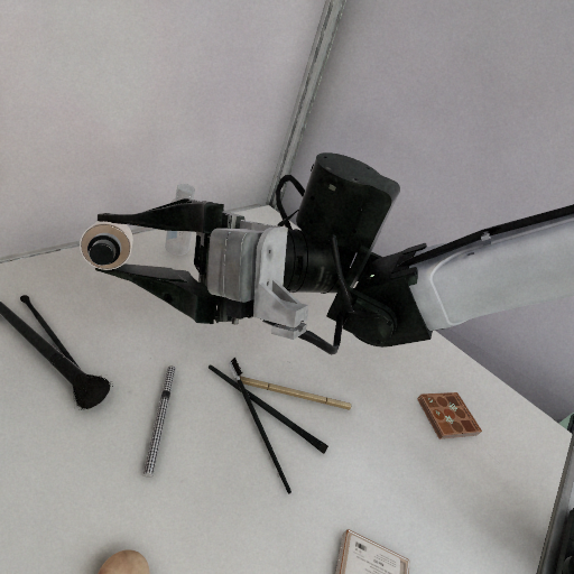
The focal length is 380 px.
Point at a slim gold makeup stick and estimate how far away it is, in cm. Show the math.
Location: (340, 405)
Edges: (241, 379), (350, 407)
Size in pixels = √((350 − 241)² + (407 − 379)²) = 113 px
True size ≈ 14.9 cm
Depth = focal length × true size ÷ size in pixels = 380 × 14.9 ÷ 113 = 50.1 cm
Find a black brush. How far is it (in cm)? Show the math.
Location: (279, 416)
Edges: (249, 396), (326, 449)
Size in pixels = √((326 − 249)² + (449 − 396)²) = 93 px
True size ≈ 11.0 cm
Depth = focal length × true size ÷ size in pixels = 380 × 11.0 ÷ 93 = 44.9 cm
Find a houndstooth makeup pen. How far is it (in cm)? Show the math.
Location: (159, 417)
Edges: (147, 477), (165, 397)
Size in pixels = √((165 − 147)² + (477 − 397)²) = 82 px
True size ≈ 8.5 cm
Depth = focal length × true size ÷ size in pixels = 380 × 8.5 ÷ 82 = 39.4 cm
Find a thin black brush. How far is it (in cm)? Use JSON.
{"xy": [61, 345], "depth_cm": 44.9}
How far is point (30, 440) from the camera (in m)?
0.370
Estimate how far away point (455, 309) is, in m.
0.293
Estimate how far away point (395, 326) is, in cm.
30.8
